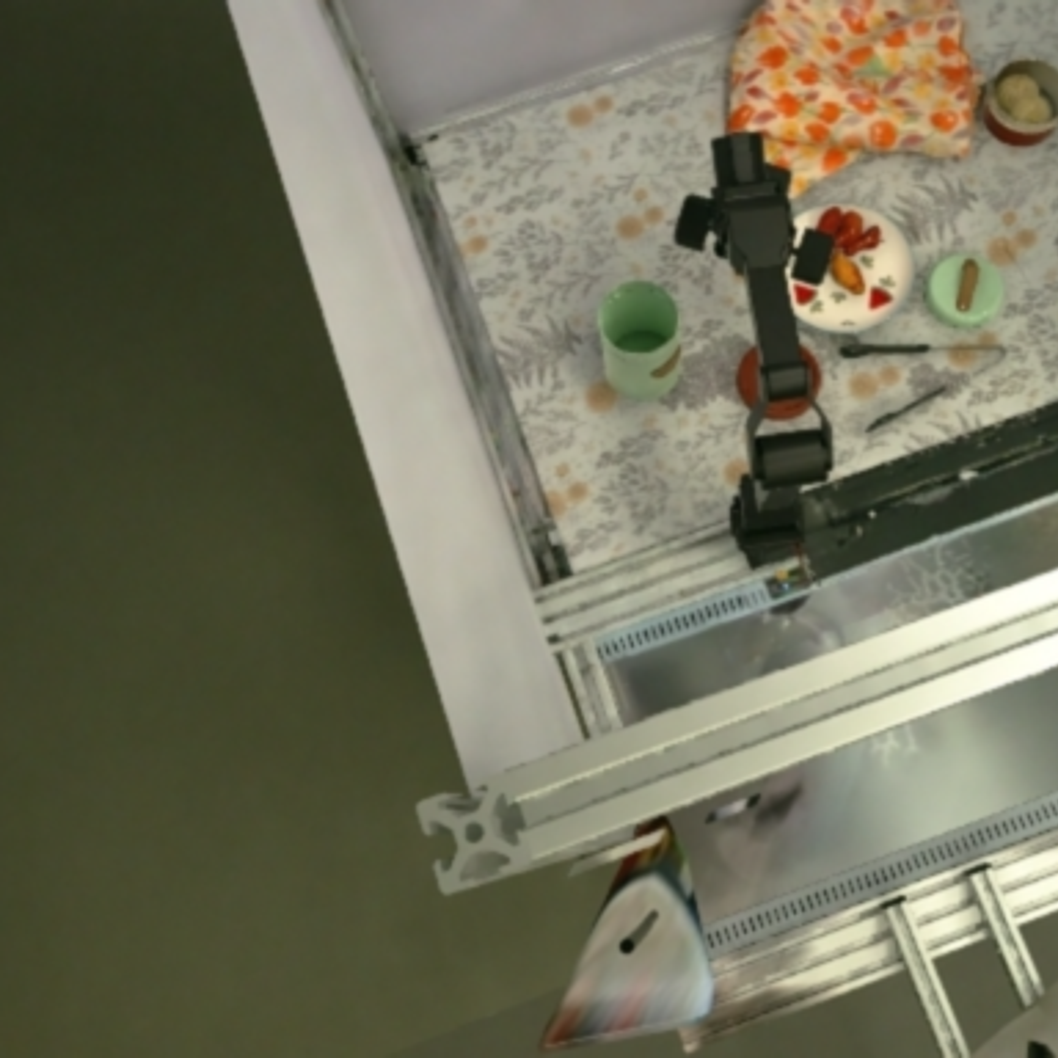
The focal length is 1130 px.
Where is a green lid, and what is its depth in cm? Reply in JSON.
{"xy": [965, 307], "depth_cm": 157.7}
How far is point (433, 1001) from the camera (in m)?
2.102
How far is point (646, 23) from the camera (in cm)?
168.5
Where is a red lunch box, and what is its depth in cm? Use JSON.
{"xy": [1007, 125], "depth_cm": 163.0}
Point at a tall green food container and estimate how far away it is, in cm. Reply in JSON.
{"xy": [629, 334], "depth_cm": 159.9}
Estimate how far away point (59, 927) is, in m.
2.154
